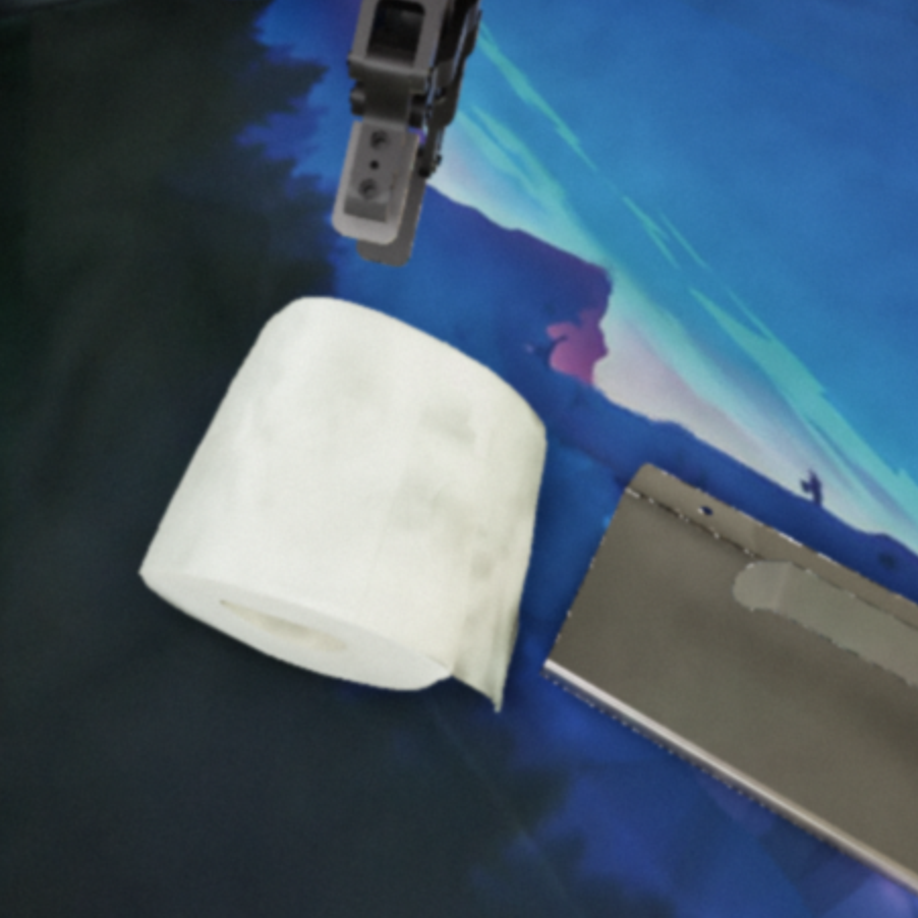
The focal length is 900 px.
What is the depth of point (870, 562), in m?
0.399
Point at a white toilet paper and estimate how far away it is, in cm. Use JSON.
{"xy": [428, 461], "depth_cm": 31.6}
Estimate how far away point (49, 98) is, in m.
0.500
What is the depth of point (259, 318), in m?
0.438
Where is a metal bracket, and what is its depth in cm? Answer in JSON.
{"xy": [733, 670], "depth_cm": 36.5}
